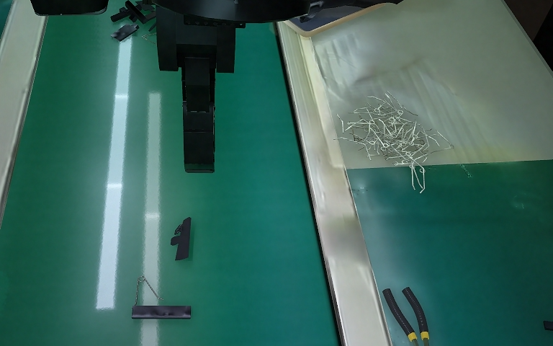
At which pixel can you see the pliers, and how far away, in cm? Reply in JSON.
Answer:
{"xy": [402, 318], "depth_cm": 47.8}

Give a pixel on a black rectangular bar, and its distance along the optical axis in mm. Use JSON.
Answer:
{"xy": [150, 311], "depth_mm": 468}

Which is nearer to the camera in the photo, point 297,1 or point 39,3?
point 297,1

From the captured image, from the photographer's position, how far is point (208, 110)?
447mm

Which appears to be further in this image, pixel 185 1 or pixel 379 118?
pixel 379 118

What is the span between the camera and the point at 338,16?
0.76 m

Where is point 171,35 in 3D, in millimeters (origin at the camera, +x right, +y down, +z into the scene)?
(-72, -94, 383)

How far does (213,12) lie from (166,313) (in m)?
0.30

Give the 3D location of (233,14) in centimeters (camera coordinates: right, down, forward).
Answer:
(-1.8, -6.7, 23.6)

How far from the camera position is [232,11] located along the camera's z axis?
0.775ft

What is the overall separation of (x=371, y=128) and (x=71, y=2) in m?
0.37

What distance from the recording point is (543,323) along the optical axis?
1.625 ft

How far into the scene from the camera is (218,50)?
393 mm

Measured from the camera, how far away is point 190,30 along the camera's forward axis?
1.259ft

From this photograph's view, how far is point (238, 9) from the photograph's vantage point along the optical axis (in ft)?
0.77

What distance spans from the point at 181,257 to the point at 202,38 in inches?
8.17

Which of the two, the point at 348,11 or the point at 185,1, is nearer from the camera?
the point at 185,1

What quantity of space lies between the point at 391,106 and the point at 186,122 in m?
0.29

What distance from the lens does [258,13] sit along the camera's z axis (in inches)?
9.40
